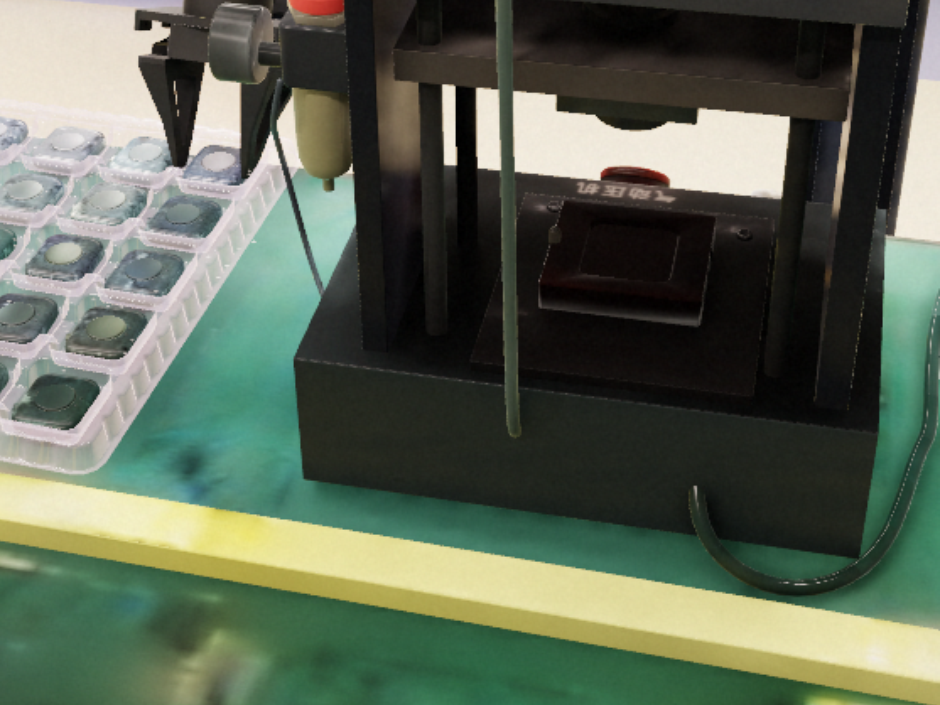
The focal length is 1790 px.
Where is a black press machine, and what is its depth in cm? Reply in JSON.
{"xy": [621, 306], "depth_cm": 87.7}
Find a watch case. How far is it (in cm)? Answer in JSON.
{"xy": [36, 196], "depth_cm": 113.8}
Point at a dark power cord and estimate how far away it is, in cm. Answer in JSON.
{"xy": [701, 513], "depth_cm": 85.3}
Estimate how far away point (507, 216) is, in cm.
76.6
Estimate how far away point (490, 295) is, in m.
0.910
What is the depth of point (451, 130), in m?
2.637
